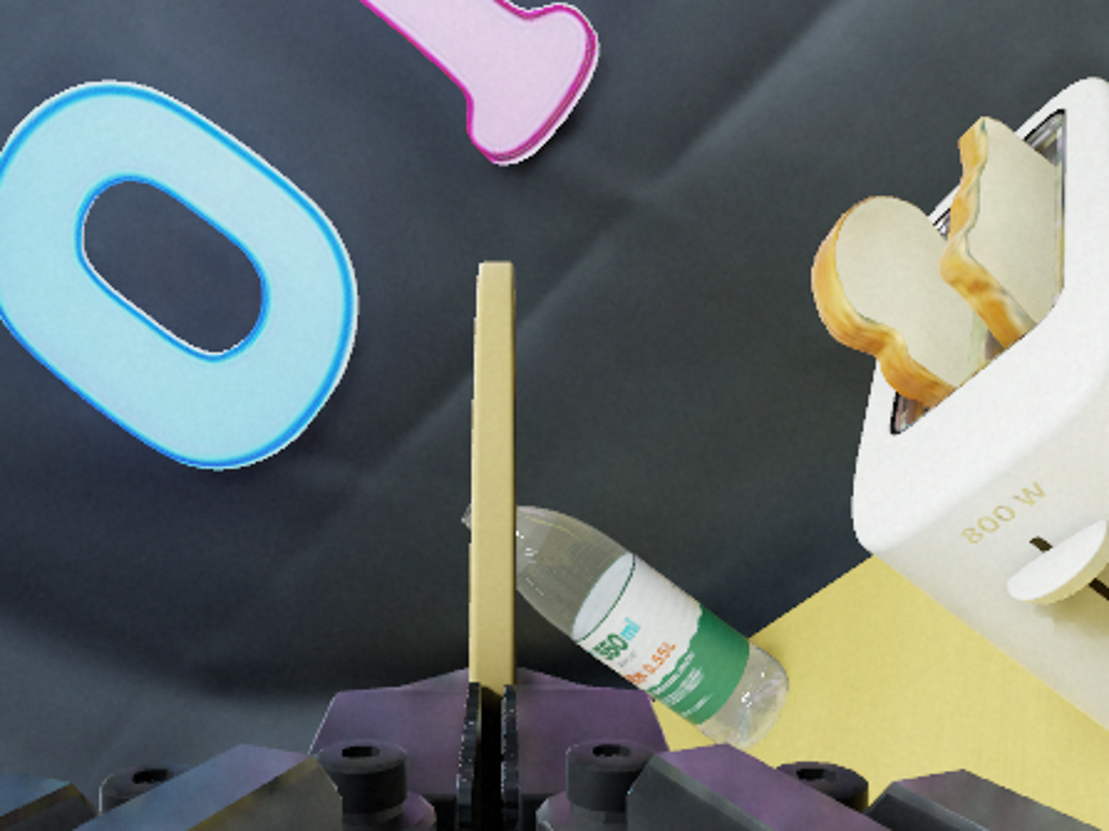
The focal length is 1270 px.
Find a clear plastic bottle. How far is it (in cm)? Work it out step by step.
Pixel: (653, 653)
Edge pixels: (610, 664), (670, 582)
Apparent span = sqrt((670 - 610)^2 + (664 - 582)^2) = 102 px
Actual span ≈ 6.1 cm
Depth = focal length * actual span / apparent span = 1270 * 6.1 / 102 = 76.0 cm
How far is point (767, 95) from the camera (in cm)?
76.1
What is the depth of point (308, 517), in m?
1.015
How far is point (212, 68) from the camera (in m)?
0.860
